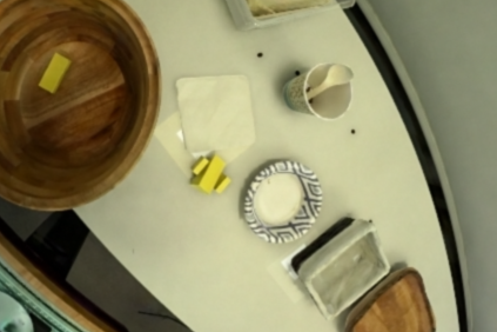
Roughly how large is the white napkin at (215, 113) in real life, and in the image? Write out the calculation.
Real span ~ 12.6 cm
Edges: (211, 76), (220, 149)
Span in pixels = sqrt((220 - 211)**2 + (149 - 76)**2) = 74 px
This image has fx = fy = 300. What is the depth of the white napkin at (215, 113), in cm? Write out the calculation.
Depth = focal length * real span / span in pixels = 300 * 12.6 / 74 = 51.1 cm
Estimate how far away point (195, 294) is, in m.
0.550
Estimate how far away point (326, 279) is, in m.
0.589
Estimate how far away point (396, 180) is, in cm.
59.8
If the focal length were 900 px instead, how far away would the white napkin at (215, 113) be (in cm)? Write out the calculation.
Depth = focal length * real span / span in pixels = 900 * 12.6 / 74 = 153.2 cm
